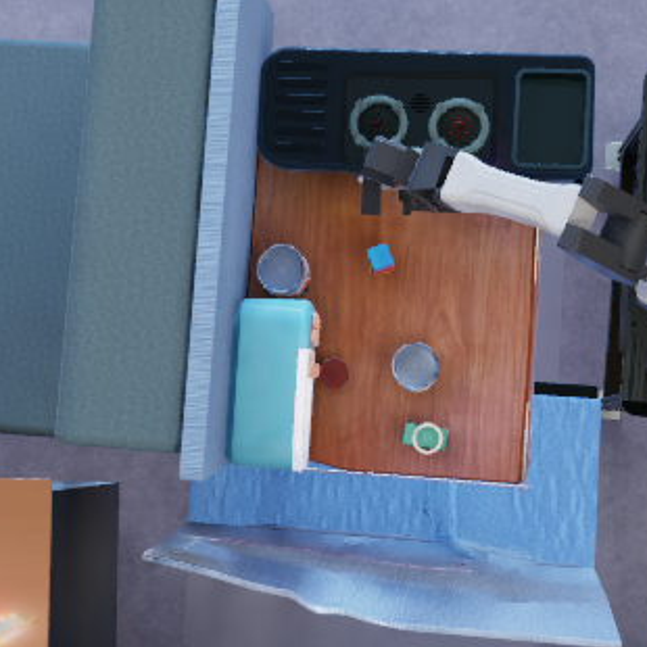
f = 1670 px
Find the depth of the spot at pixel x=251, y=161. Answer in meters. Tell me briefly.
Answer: 2.35 metres from the camera.
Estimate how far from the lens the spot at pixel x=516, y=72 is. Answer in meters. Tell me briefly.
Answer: Roughly 2.34 metres from the viewpoint.
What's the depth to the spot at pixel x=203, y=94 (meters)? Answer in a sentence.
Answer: I'd say 2.11 metres.
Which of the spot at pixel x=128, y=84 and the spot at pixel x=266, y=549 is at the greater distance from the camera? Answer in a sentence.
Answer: My answer is the spot at pixel x=266, y=549.
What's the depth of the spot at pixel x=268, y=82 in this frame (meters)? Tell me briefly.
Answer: Maybe 2.36 metres.
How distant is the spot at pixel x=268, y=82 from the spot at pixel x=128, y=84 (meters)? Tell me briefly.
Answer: Roughly 0.31 metres.
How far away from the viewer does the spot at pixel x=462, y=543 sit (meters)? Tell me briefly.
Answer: 2.60 metres.
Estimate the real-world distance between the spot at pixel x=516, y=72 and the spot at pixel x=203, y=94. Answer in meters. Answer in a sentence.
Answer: It's about 0.49 metres.
